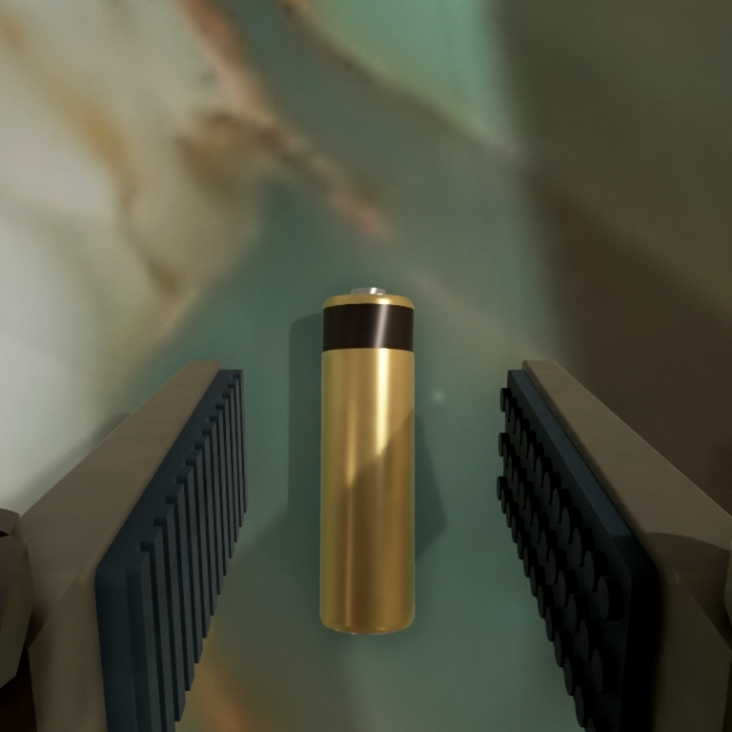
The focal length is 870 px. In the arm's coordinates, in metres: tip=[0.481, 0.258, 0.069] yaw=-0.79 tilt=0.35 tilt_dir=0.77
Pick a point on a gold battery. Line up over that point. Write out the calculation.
Gold battery: pixel (363, 524)
Where the gripper would land: (371, 439)
Gap right in the image ≈ -0.001 m
Gap up in the image ≈ -0.011 m
Image right, in the arm's axes = (cos(yaw), sin(yaw)) = (cos(-0.79), sin(-0.79)) = (0.704, -0.710)
Image up, in the arm's axes = (-sin(yaw), cos(yaw)) = (0.710, 0.704)
Move = gap right * image right + gap up * image up = -0.001 * (0.704, -0.710) + (-0.011) * (0.710, 0.704) = (-0.009, -0.007) m
New position = tip + move = (0.481, 0.258) + (-0.009, -0.007) = (0.472, 0.251) m
Distance to move = sqrt((-0.009)^2 + (-0.007)^2) = 0.011 m
Lined up before moving (within 0.02 m)? 0.011 < 0.02, so yes
